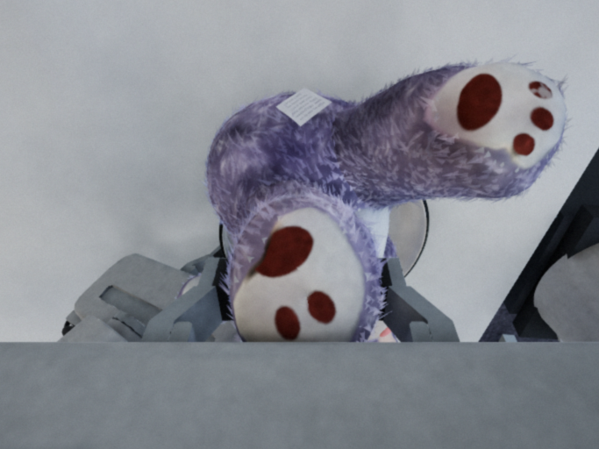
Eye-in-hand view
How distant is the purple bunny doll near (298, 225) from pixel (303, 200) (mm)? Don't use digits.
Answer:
thirteen millimetres
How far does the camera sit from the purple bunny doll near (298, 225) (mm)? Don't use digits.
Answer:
one hundred twenty-seven millimetres
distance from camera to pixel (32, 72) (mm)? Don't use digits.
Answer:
three hundred twenty-two millimetres
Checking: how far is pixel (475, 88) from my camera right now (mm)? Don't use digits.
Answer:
one hundred forty-two millimetres
